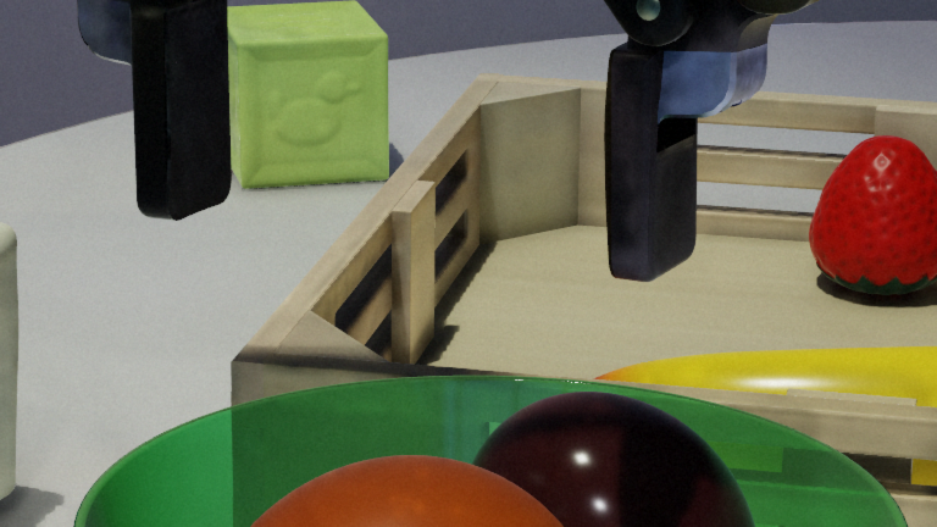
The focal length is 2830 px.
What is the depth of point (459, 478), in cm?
47.6
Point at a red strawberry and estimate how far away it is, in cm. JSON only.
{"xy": [888, 250], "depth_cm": 85.5}
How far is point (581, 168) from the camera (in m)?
0.93
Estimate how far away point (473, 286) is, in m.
0.88
